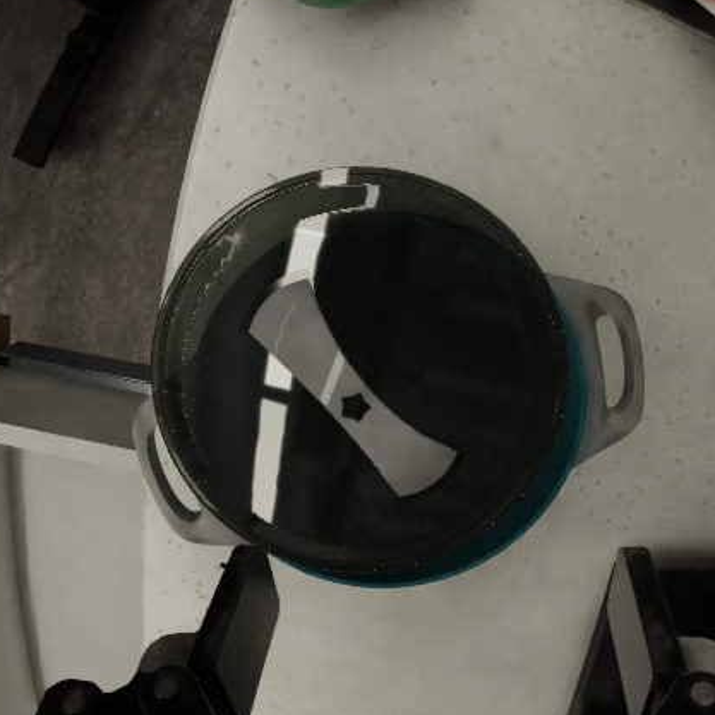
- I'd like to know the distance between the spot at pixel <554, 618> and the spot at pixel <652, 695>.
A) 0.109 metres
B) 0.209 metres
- B)
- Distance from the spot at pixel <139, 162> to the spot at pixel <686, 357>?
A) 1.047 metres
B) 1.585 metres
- A)
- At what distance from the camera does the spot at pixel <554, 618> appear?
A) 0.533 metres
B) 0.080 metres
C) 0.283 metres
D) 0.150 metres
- C)
